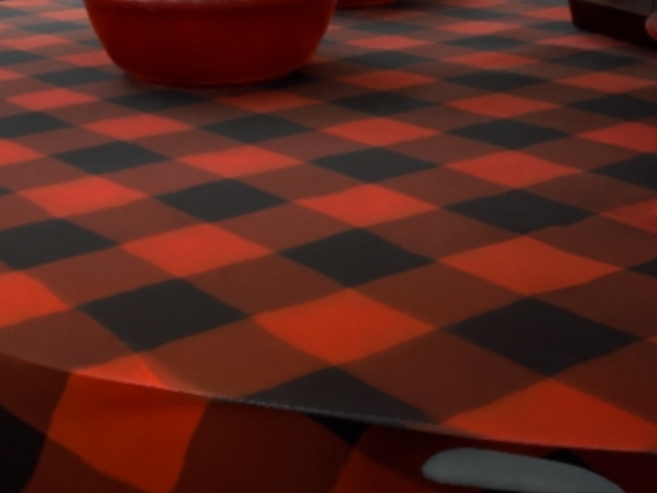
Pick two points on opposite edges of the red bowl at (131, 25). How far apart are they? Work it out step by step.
Actual size ≈ 13.1 cm
Opposite edges: (94, 27), (329, 25)
Size in pixels = √((329 - 94)² + (27 - 25)²) = 235 px
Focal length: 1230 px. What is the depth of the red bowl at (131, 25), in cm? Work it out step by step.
Depth = focal length × actual size / size in pixels = 1230 × 13.1 / 235 = 68.6 cm
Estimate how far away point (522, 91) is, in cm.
65.6
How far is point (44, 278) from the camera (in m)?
0.420
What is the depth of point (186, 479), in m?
0.343
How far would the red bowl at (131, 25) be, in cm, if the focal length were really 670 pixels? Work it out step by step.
Depth = focal length × actual size / size in pixels = 670 × 13.1 / 235 = 37.3 cm
